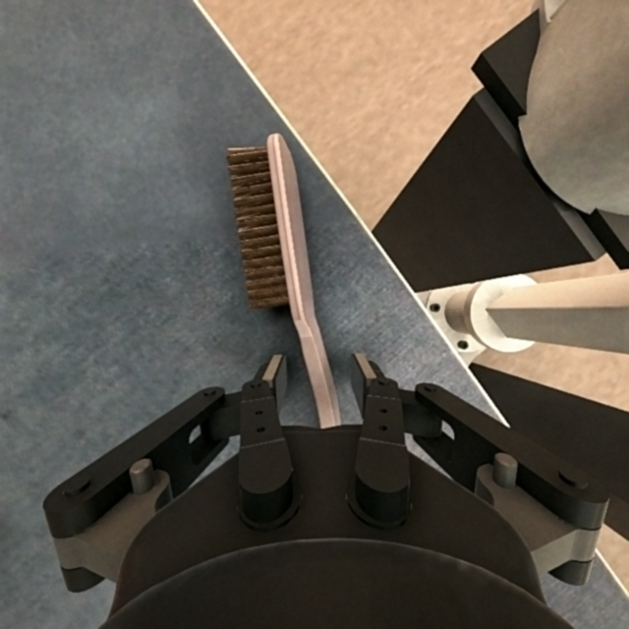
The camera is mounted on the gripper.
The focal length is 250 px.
Checking the spot at pixel 16,19 against the pale pink brush near 272,237, the farther from the camera turns out to be the spot at pixel 16,19.
Of the spot at pixel 207,329 and the spot at pixel 467,178, the camera is closer to the spot at pixel 207,329.
The camera sees the spot at pixel 346,371 at a depth of 16.6 cm.
Of the spot at pixel 572,130 and the spot at pixel 592,589, the one nearer the lens is the spot at pixel 572,130.
Measured from the camera, the spot at pixel 42,578 is 16.5 cm away.
The estimated distance from the spot at pixel 592,589 to the pale pink brush near 272,237 is 31.5 cm.
The distance from the spot at pixel 572,130 to the spot at pixel 42,578 is 43.1 cm.
